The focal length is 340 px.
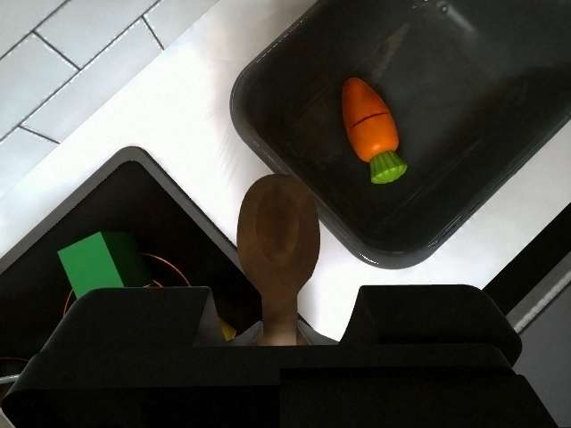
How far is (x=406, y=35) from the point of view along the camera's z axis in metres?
0.297

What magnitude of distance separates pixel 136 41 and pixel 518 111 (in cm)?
30.1

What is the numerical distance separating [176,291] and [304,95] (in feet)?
0.877

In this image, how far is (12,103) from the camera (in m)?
0.186

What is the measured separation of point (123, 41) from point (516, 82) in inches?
12.14

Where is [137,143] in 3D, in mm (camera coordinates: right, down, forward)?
(-103, -50, 235)

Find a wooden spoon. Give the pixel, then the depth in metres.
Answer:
(291, 222), 0.146 metres

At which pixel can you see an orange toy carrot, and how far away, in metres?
(361, 96), 0.260 metres

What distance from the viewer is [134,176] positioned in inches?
9.04

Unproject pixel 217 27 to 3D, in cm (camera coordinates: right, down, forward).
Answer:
(-4.9, -13.4, 24.0)

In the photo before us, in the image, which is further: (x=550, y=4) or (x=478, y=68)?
(x=478, y=68)

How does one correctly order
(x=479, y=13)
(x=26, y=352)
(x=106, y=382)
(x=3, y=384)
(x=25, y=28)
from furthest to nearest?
(x=479, y=13) > (x=26, y=352) > (x=3, y=384) > (x=25, y=28) > (x=106, y=382)

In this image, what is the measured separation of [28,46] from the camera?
16.8cm

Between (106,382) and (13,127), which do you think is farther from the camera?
(13,127)

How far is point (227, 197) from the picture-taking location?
23.1cm

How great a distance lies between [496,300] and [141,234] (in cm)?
80.8

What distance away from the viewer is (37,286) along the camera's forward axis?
0.225 meters

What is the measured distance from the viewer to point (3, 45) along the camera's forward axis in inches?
6.26

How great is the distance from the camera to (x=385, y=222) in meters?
0.284
